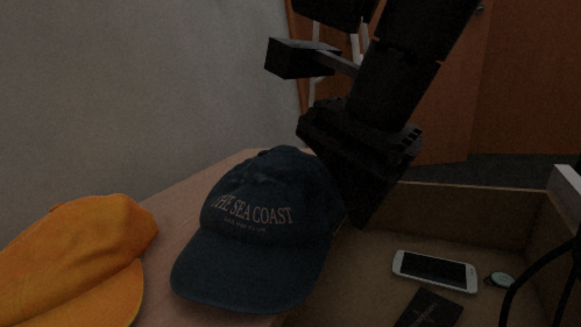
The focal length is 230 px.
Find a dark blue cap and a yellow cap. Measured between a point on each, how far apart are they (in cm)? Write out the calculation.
Dark blue cap: pixel (273, 243), depth ≈ 24.0 cm
Yellow cap: pixel (89, 296), depth ≈ 21.9 cm
Offset in the image plane ≈ 17.6 cm
Depth offset = 24.0 - 21.9 = 2.1 cm
Straight-line distance = sqrt(offset in the image plane^2 + depth offset^2) = sqrt(17.6^2 + 2.1^2) = 17.7 cm
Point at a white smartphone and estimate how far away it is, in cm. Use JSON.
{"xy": [462, 272], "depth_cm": 39.7}
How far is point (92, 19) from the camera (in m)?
0.44
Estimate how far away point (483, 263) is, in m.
0.42
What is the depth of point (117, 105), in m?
0.48
